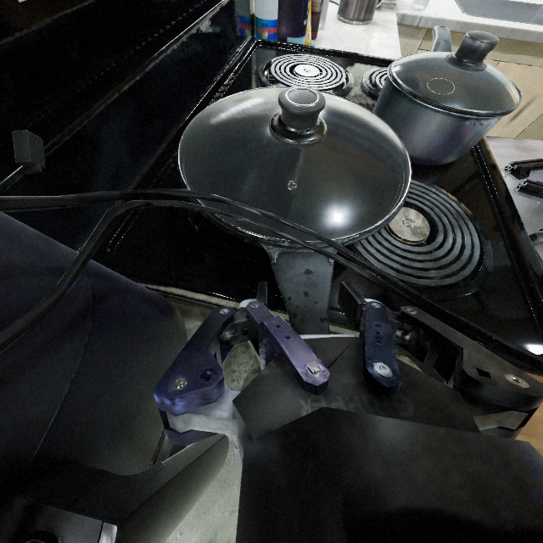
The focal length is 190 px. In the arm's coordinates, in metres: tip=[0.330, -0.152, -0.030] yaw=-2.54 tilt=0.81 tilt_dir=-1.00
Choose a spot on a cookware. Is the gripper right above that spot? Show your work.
Cookware: at (459, 82)
Going straight down, the gripper lands at: (301, 290)
Offset right in the image ≈ 0.228 m
Offset up in the image ≈ 0.284 m
Image right, in the arm's axes = (cos(yaw), sin(yaw)) = (cos(-2.54), sin(-2.54)) = (-0.824, -0.566)
Image up, in the arm's axes = (-sin(yaw), cos(yaw)) = (0.566, -0.824)
Move = offset right × image right + offset up × image up = 0.228 × (-0.824, -0.566) + 0.284 × (0.566, -0.824) = (-0.027, -0.363) m
Goal = tip + move = (0.330, -0.152) + (-0.027, -0.363) = (0.303, -0.515) m
Length of the move = √((-0.027)² + (-0.363)²) = 0.364 m
Lined up (within 0.02 m)? 0.364 ≥ 0.02, so no
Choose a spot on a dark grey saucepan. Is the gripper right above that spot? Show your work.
Dark grey saucepan: at (442, 138)
Going straight down, the gripper lands at: (301, 290)
Offset right in the image ≈ 0.231 m
Offset up in the image ≈ 0.245 m
Image right, in the arm's axes = (cos(yaw), sin(yaw)) = (cos(-2.54), sin(-2.54)) = (-0.824, -0.566)
Image up, in the arm's axes = (-sin(yaw), cos(yaw)) = (0.566, -0.824)
Move = offset right × image right + offset up × image up = 0.231 × (-0.824, -0.566) + 0.245 × (0.566, -0.824) = (-0.052, -0.333) m
Goal = tip + move = (0.330, -0.152) + (-0.052, -0.333) = (0.278, -0.485) m
Length of the move = √((-0.052)² + (-0.333)²) = 0.337 m
Lined up (within 0.02 m)? 0.337 ≥ 0.02, so no
